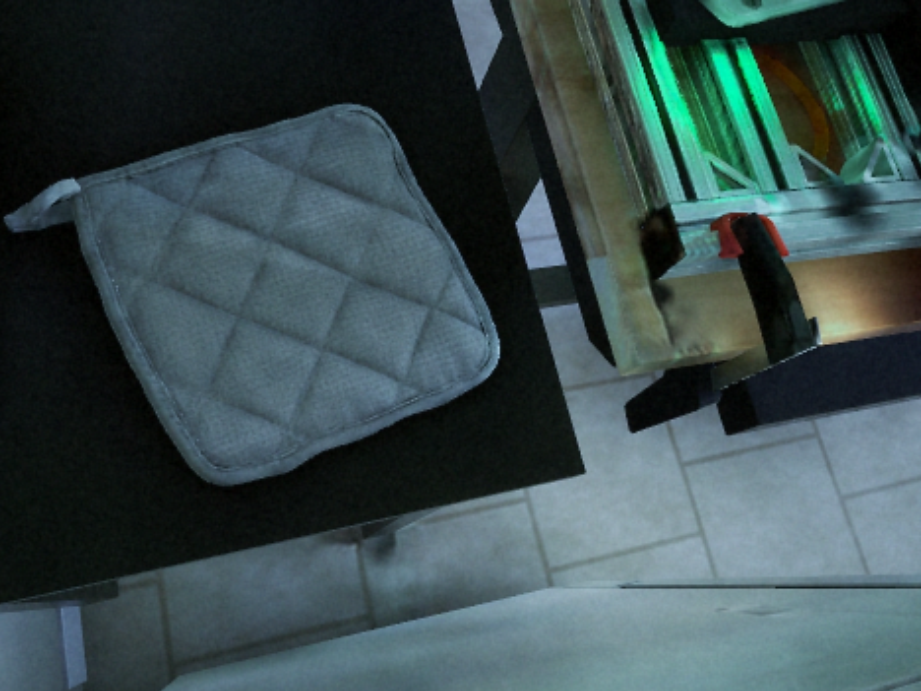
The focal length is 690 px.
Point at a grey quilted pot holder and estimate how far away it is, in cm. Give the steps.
Pixel: (248, 300)
Edge pixels: (126, 358), (427, 200)
Span in pixels = √((427 - 126)² + (358 - 200)²) = 340 px
Physical span ≈ 21.2 cm
Distance = focal length × physical span / span in pixels = 690 × 21.2 / 340 = 43.0 cm
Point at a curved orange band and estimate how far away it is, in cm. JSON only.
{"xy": [811, 111], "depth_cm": 57.4}
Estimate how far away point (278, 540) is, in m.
0.39
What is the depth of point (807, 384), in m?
1.13
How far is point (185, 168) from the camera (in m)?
0.43
